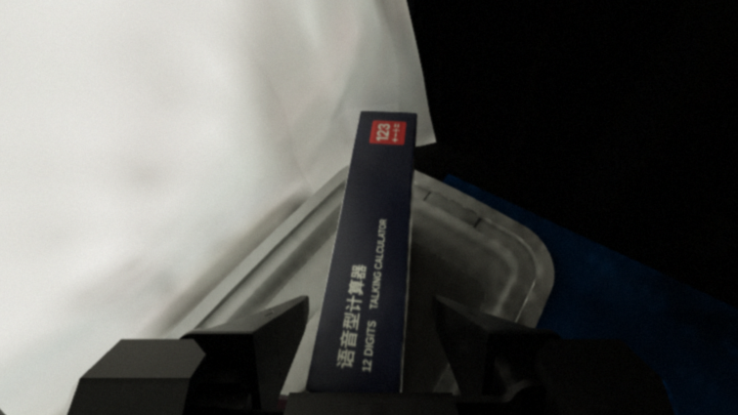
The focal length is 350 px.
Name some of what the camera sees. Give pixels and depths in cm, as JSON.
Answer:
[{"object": "calculator box", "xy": [340, 352], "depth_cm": 15.2}]

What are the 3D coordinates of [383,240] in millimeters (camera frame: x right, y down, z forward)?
(8, 17, 183)

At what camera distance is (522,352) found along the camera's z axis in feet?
0.426

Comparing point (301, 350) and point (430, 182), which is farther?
point (430, 182)

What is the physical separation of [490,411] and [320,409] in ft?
0.186

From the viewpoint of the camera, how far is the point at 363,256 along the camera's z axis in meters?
0.179

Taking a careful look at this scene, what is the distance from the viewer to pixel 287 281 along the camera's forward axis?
327 mm

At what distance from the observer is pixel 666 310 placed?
288mm

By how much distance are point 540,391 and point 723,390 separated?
0.256m

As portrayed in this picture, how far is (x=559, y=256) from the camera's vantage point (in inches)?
12.68

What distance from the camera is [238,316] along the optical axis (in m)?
0.304

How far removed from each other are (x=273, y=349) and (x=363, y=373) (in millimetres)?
39

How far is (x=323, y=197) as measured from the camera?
1.175ft

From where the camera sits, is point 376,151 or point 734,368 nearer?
point 376,151

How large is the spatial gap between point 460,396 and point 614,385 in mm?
45

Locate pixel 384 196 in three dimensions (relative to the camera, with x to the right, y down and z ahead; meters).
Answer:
(0.009, -0.006, 0.199)

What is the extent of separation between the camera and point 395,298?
0.164 metres

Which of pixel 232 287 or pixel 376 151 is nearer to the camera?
pixel 376 151
